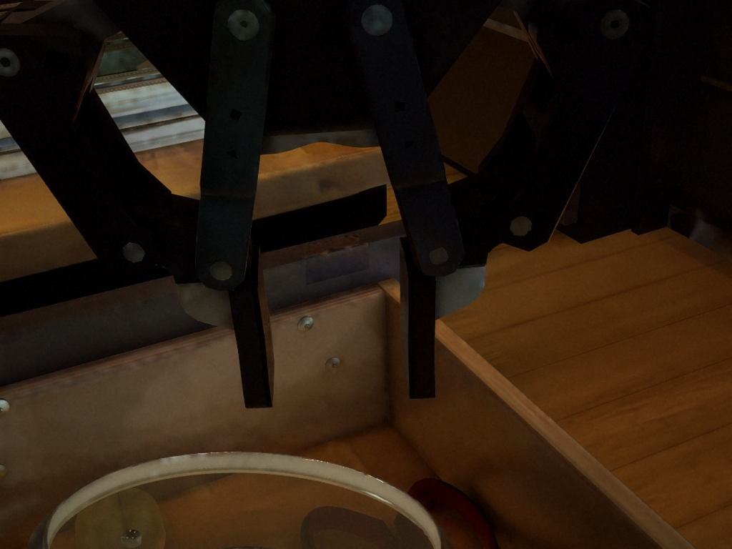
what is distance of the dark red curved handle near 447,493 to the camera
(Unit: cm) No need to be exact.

48 cm

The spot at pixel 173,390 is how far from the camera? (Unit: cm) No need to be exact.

47 cm

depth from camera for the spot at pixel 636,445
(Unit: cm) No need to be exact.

145 cm

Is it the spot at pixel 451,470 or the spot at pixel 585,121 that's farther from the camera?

the spot at pixel 451,470

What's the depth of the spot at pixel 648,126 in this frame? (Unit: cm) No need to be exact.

196 cm

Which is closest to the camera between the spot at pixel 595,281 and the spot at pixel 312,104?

the spot at pixel 312,104

